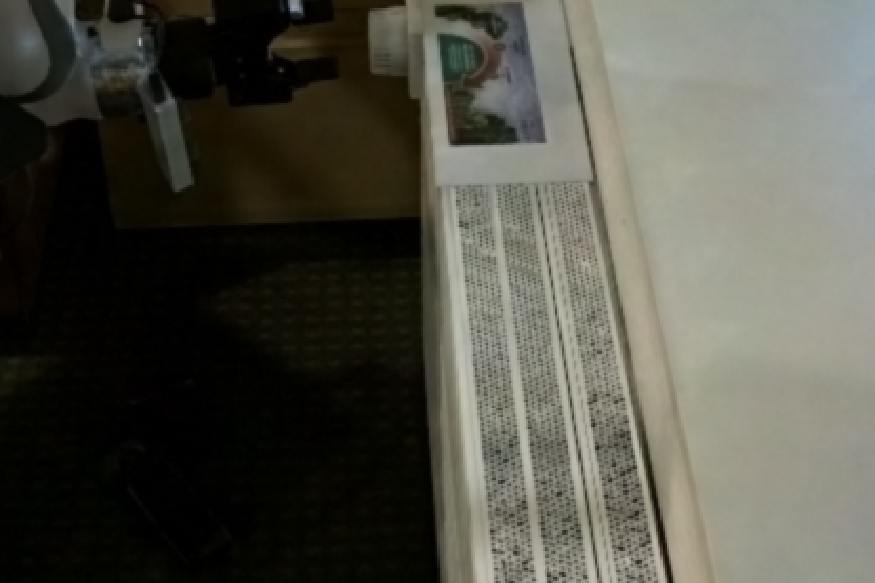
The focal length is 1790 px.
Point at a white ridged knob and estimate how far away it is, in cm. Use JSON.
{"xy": [394, 30], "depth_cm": 157.1}
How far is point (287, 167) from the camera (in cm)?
211.1
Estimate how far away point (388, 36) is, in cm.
157.1
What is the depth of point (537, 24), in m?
1.542
